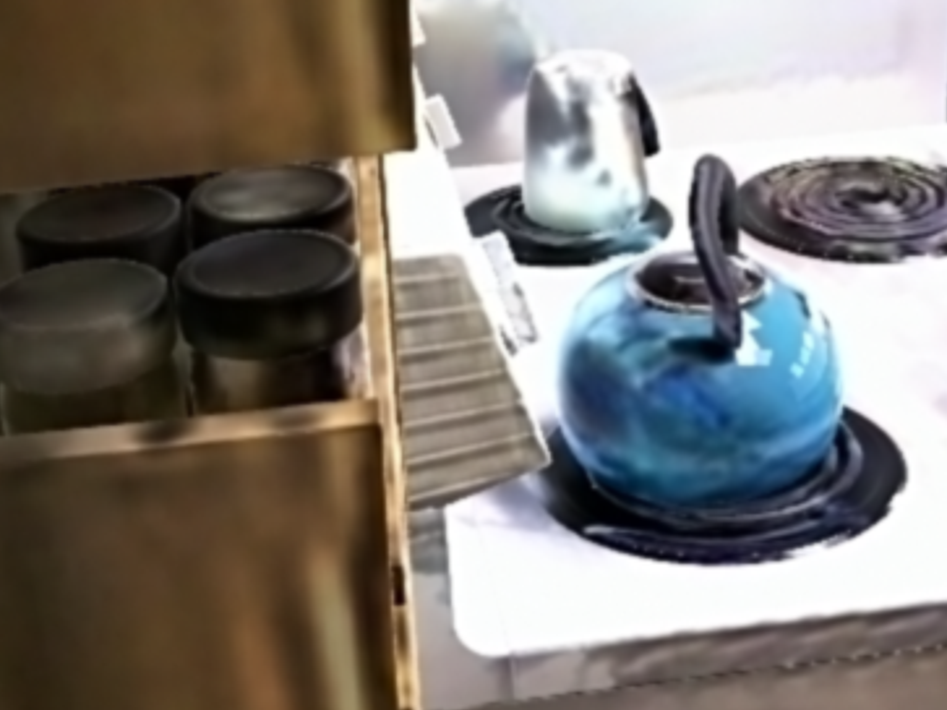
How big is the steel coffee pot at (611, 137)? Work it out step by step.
True size ≈ 15.2 cm
Edge pixels: (590, 50), (590, 232)
Size in pixels = 232 - 50 = 182 px
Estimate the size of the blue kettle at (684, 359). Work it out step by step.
True size ≈ 18.1 cm
Edge pixels: (563, 438), (800, 284)
Size in pixels = √((800 - 563)² + (438 - 284)²) = 283 px
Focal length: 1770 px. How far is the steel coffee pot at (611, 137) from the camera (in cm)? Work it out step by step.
Depth = focal length × true size / size in pixels = 1770 × 15.2 / 182 = 147.8 cm
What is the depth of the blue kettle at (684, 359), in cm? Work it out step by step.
Depth = focal length × true size / size in pixels = 1770 × 18.1 / 283 = 113.2 cm
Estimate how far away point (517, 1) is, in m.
1.833
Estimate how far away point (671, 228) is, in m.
1.523
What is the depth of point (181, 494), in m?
0.359
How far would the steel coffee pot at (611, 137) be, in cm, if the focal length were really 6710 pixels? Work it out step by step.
Depth = focal length × true size / size in pixels = 6710 × 15.2 / 182 = 560.4 cm
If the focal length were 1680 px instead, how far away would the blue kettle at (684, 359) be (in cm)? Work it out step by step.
Depth = focal length × true size / size in pixels = 1680 × 18.1 / 283 = 107.4 cm
